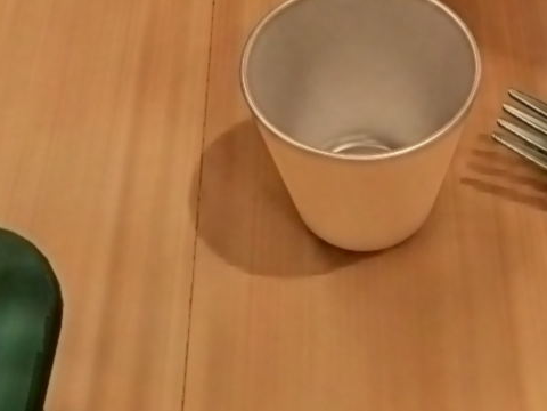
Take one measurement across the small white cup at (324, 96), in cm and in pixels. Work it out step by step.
Actual size ≈ 6.4 cm
Endpoints: (240, 63), (455, 149)
Size in pixels = √((455 - 240)² + (149 - 63)²) = 232 px
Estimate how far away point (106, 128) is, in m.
0.349
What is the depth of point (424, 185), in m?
0.290
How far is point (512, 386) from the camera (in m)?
0.292
